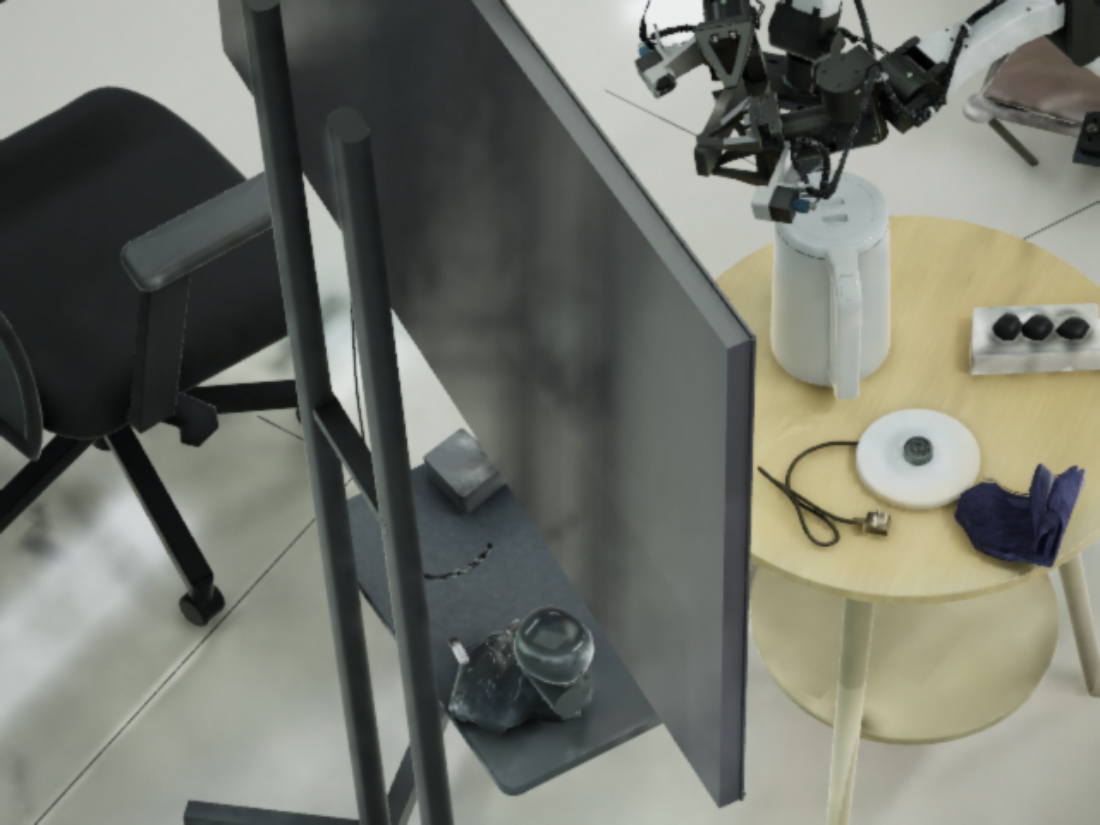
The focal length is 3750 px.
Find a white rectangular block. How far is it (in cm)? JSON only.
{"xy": [1076, 339], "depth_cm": 452.0}
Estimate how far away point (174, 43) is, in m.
5.958
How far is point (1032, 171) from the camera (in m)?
5.688
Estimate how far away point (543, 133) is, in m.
3.543
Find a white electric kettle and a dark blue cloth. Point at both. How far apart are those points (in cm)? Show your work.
White electric kettle: pixel (848, 294), depth ≈ 432.8 cm
Dark blue cloth: pixel (1026, 521), depth ≈ 434.6 cm
Gap across the image ≈ 33.6 cm
Depth gap = 434.6 - 432.8 = 1.8 cm
Straight-line distance = sqrt(gap across the image^2 + depth gap^2) = sqrt(33.6^2 + 1.8^2) = 33.6 cm
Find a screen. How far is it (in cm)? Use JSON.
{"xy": [635, 354], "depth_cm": 353.9}
